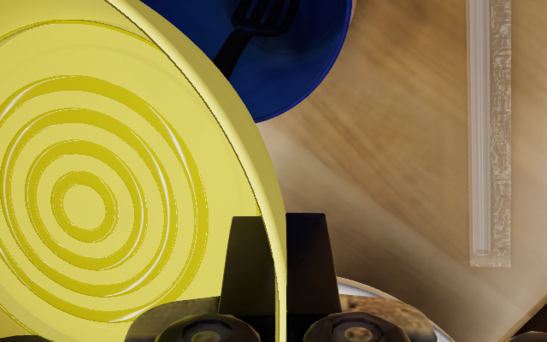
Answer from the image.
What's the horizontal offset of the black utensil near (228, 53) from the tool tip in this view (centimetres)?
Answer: Left 1.7 centimetres
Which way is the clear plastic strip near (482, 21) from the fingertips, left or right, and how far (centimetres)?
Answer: Right 8.7 centimetres
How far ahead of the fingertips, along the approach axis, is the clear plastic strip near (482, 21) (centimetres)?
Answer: 16.4 centimetres
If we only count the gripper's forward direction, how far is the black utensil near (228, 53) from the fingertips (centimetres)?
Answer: 12.2 centimetres
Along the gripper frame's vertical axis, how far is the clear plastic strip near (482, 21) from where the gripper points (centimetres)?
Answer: Up 3.4 centimetres
